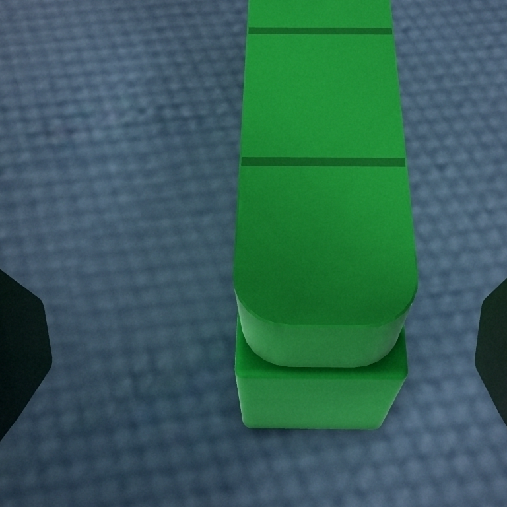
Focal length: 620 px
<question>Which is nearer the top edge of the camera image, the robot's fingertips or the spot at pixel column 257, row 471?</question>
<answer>The robot's fingertips are nearer the top of the camera image than the spot at pixel column 257, row 471.</answer>
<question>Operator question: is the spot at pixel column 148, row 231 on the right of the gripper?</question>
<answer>Nope.</answer>
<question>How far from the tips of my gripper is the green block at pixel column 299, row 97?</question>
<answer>4.6 cm.</answer>
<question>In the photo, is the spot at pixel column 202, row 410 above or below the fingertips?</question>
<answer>The spot at pixel column 202, row 410 appears below the fingertips in the photo.</answer>
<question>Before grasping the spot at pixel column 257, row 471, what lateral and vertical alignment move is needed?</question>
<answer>Translate 0.3 cm to the left and 4.9 cm down.</answer>
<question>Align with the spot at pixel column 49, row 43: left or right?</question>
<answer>Going by the photo, left.</answer>
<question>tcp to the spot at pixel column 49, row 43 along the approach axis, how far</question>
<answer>The spot at pixel column 49, row 43: 12.6 cm.</answer>
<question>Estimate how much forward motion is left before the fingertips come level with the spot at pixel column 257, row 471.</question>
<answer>Roughly 2.5 cm.</answer>
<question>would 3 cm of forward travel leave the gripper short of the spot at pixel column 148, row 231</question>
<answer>Yep.</answer>
